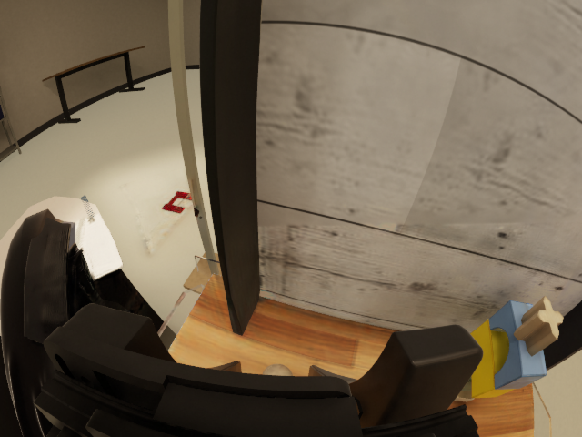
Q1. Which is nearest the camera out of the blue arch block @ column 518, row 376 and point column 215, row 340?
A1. the blue arch block @ column 518, row 376

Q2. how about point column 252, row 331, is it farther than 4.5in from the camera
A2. yes

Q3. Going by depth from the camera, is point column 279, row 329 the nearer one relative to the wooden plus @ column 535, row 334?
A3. no

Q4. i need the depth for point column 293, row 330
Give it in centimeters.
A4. 21.9cm

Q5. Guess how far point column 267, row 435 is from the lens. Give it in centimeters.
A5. 2.4cm

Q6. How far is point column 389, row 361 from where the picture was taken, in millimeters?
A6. 45mm

